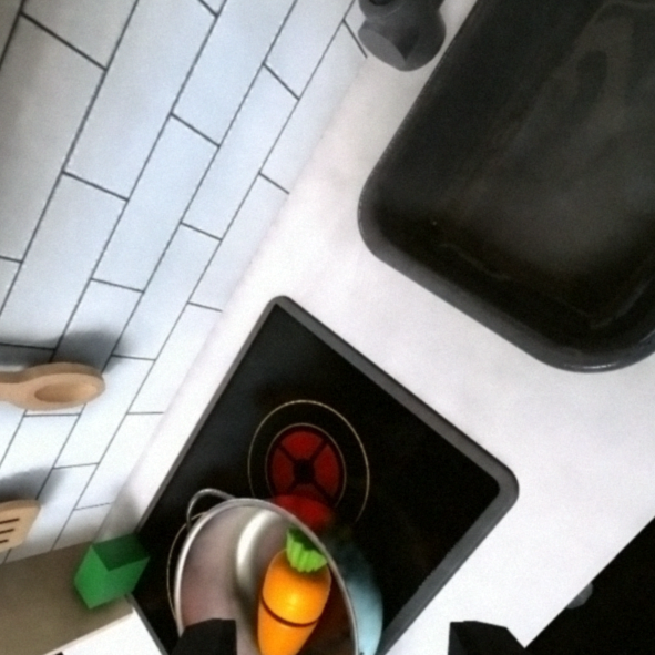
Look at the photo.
- Tell me the distance from the camera to the green block seen at column 110, row 567.
- 12.7 inches
- distance camera the orange toy carrot seen at column 283, row 640
- 9.8 inches
- How far off is the green block seen at column 110, row 567 from the orange toy carrot seen at column 283, row 640?
- 6.0 inches
- need distance the spot at column 450, row 525 to the spot at column 528, row 144
- 9.5 inches
